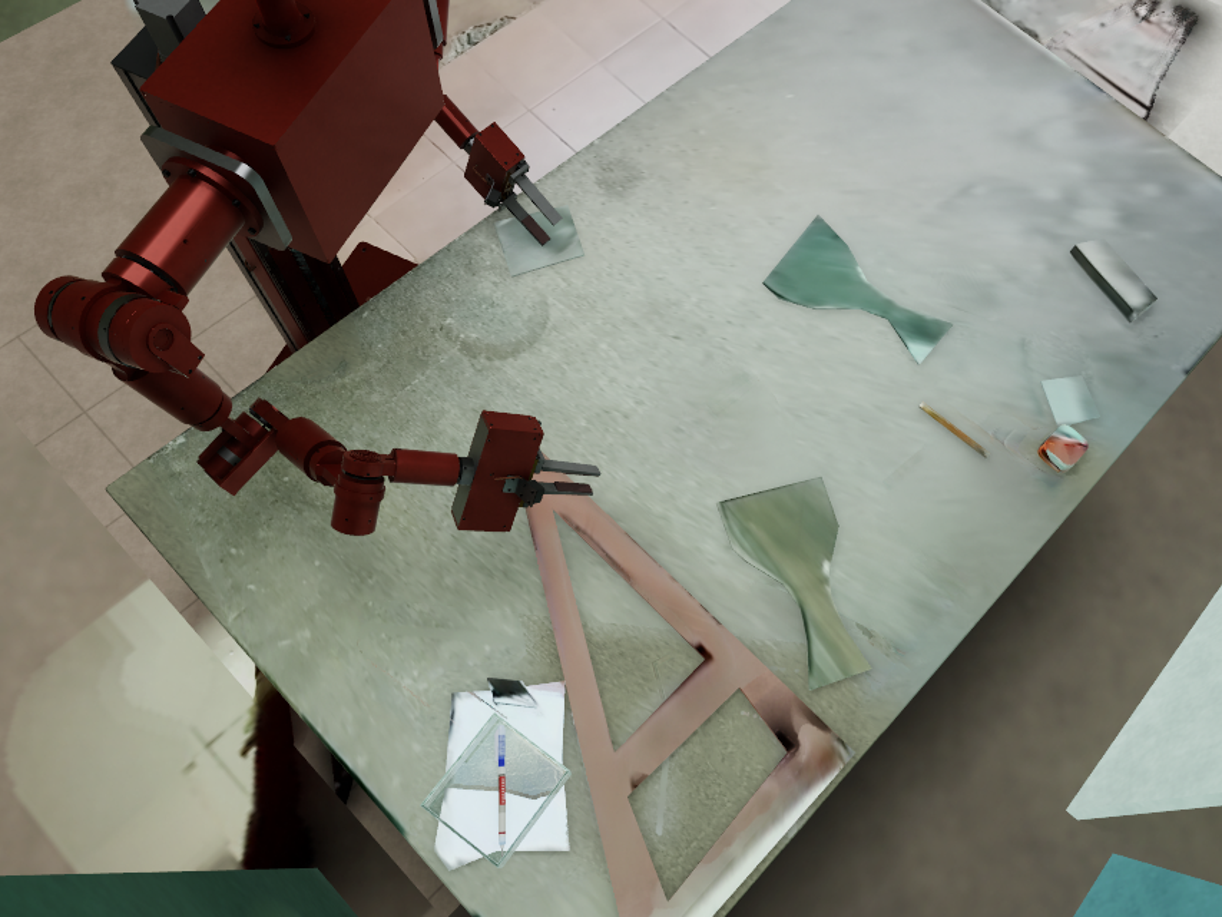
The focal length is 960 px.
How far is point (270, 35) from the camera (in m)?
1.091
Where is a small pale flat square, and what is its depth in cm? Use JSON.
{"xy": [1063, 407], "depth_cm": 167.4}
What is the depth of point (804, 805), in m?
1.371
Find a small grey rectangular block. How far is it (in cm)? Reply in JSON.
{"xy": [1115, 281], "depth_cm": 175.7}
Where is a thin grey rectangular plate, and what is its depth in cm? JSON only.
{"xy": [519, 244], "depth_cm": 168.9}
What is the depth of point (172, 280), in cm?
106.2
